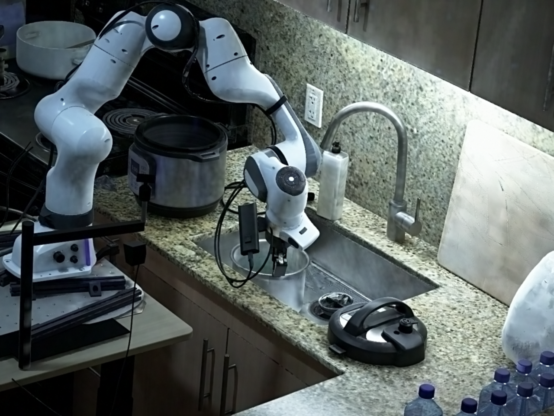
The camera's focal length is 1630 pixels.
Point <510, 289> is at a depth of 3.85 m.
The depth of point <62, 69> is 4.76 m.
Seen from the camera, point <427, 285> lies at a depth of 3.99 m.
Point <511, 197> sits 3.83 m from the camera.
